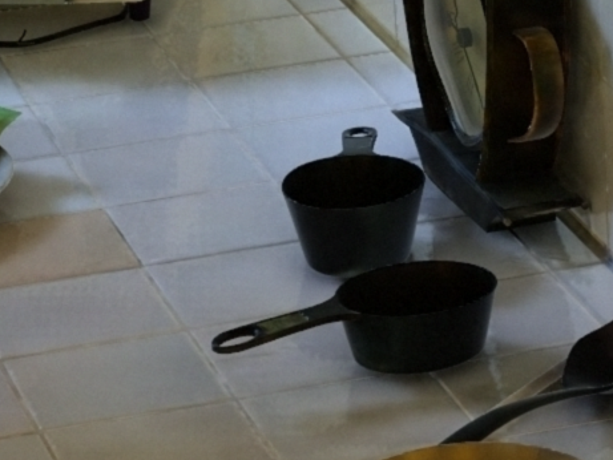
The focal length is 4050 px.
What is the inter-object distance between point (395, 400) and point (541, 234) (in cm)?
26.3

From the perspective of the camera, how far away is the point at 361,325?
2255 millimetres

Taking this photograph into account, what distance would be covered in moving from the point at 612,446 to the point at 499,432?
65mm

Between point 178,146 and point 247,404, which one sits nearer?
point 247,404

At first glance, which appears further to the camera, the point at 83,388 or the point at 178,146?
the point at 178,146

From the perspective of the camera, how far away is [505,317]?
7.680 ft

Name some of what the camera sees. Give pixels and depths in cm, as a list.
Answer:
- black handled container (439, 305): 232.3 cm
- black clock (472, 68): 245.6 cm
- black cup (338, 237): 239.7 cm

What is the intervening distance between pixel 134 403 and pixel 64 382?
56mm

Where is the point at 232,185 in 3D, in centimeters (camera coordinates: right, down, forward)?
(-4.7, -2.8, 258.3)

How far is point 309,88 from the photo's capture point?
2.755 metres

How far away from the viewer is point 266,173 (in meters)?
2.601

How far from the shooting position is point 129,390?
2.275m

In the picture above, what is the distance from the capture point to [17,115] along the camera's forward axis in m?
2.610

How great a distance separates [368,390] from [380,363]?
20mm

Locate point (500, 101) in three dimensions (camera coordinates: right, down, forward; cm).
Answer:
(11.6, -7.7, 242.3)

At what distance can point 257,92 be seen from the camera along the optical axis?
275.4cm

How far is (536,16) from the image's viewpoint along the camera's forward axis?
2400mm

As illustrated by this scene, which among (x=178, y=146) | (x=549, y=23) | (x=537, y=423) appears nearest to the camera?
(x=537, y=423)
